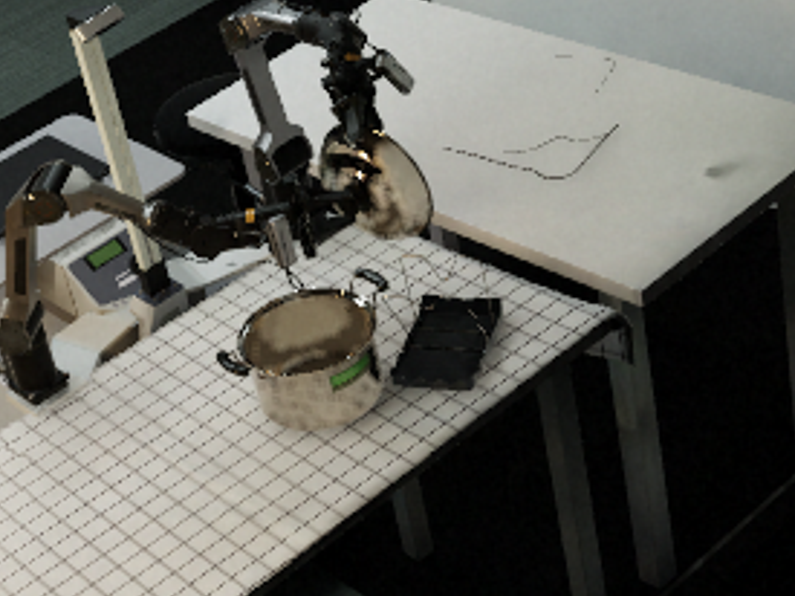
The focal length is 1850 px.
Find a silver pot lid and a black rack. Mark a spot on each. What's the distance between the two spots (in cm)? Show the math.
Silver pot lid: at (400, 206), depth: about 281.4 cm
Black rack: at (461, 345), depth: about 298.6 cm
Difference across the image: about 25.2 cm
Depth difference = 298.6 - 281.4 = 17.2 cm
Distance = sqrt(difference across the image^2 + depth difference^2) = sqrt(25.2^2 + 17.2^2) = 30.5 cm
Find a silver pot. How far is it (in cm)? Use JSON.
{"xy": [287, 348], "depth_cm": 303.5}
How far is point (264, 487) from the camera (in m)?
2.809
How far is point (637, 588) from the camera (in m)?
3.474
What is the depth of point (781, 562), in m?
3.451
